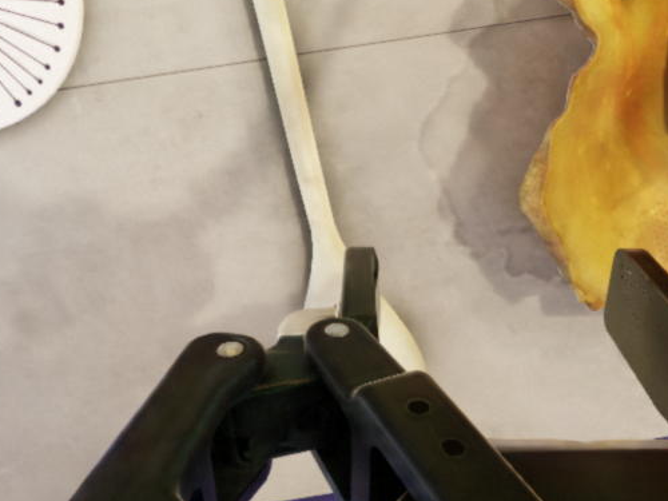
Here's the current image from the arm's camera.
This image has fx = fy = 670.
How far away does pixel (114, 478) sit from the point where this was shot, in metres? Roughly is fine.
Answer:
~0.09m
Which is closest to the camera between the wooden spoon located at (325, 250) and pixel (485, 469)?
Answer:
Pixel (485, 469)
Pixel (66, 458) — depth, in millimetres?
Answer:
~331mm
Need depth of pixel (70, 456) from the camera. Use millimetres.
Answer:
~330mm
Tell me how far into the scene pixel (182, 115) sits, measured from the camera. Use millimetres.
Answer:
~266mm
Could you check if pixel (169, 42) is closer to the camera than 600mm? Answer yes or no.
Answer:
Yes
